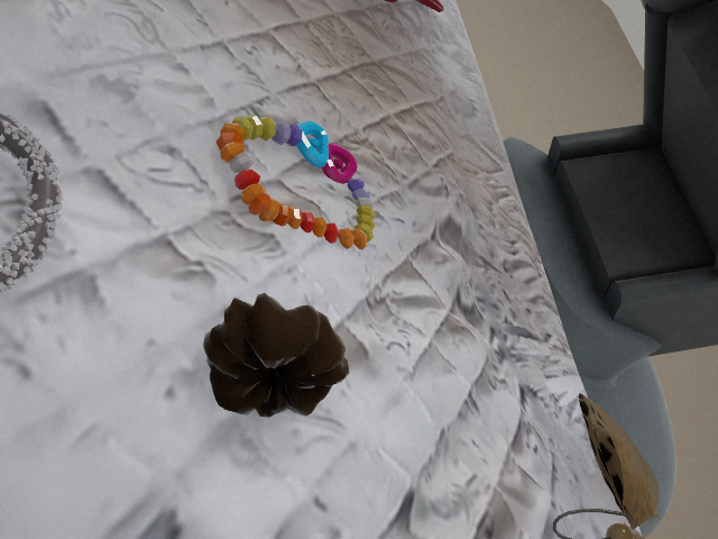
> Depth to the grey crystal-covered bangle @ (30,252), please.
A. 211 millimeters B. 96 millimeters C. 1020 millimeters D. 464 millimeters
A
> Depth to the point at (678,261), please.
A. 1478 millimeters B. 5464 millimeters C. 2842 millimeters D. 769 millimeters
D
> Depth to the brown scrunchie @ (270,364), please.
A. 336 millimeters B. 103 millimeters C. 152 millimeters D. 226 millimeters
D
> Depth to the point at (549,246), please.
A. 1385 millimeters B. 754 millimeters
B
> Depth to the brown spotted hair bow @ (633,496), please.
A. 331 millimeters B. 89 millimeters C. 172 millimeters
A
